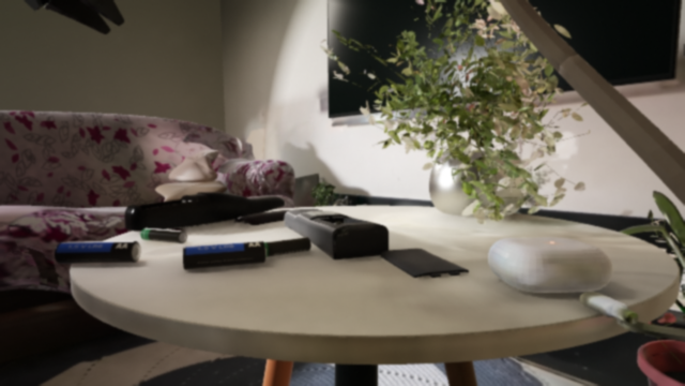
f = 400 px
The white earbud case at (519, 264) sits 192 mm from the camera.
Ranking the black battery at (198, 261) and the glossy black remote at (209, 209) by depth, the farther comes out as the glossy black remote.
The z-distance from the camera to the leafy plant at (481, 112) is 392 mm.
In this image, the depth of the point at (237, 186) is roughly 2001 mm.
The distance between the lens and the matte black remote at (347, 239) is 268 mm.
